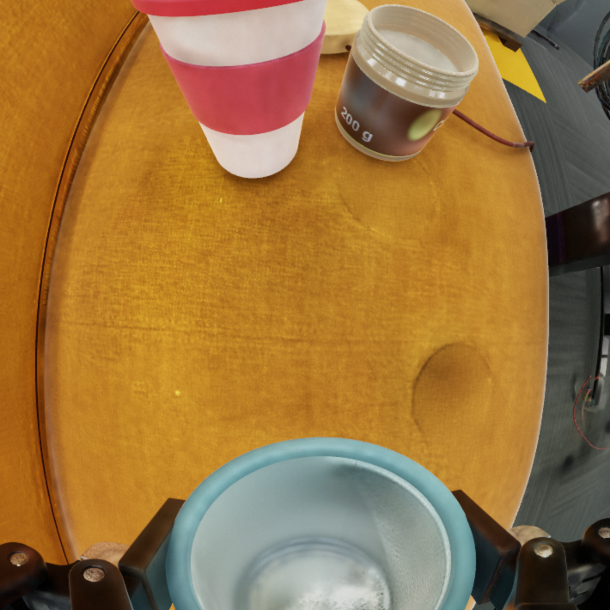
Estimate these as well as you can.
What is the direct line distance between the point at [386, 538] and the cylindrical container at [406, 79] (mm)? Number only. 233
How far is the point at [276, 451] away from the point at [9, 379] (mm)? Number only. 241
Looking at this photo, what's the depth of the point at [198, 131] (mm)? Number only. 220
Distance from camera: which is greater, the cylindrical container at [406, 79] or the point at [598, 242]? point at [598, 242]
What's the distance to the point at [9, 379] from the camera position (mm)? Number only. 159
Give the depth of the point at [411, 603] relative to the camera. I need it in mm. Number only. 65
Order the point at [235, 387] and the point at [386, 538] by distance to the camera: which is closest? point at [386, 538]
